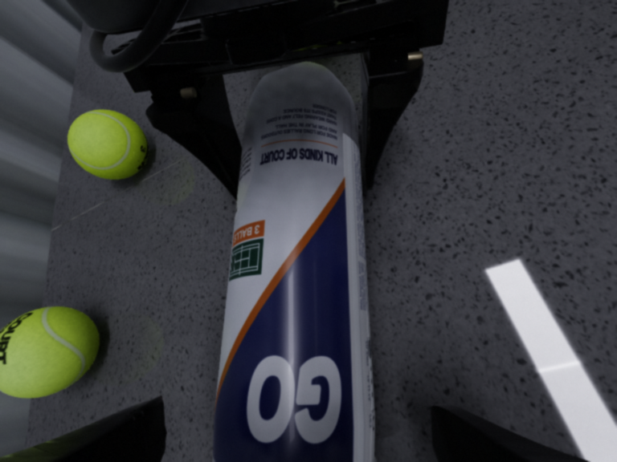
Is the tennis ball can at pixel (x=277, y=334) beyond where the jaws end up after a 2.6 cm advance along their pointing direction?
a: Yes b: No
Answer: b
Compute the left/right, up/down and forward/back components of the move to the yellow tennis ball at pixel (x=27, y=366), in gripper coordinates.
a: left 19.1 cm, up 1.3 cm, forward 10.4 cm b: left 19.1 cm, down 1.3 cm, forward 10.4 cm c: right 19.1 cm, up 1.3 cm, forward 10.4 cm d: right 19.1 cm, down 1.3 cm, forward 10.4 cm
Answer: b
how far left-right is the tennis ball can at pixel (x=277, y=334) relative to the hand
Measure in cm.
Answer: Left 0.8 cm
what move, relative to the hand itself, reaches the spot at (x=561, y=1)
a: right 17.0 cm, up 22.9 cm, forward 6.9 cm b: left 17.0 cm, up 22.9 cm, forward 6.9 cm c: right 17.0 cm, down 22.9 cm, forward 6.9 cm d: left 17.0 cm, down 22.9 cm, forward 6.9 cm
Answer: a
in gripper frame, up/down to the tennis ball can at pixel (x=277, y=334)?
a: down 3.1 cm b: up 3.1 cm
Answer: b
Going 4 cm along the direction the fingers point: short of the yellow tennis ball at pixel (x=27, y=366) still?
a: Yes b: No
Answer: a
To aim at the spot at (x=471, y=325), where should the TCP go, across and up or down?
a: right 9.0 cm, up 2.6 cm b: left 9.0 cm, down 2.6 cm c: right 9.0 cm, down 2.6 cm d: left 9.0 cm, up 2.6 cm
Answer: a
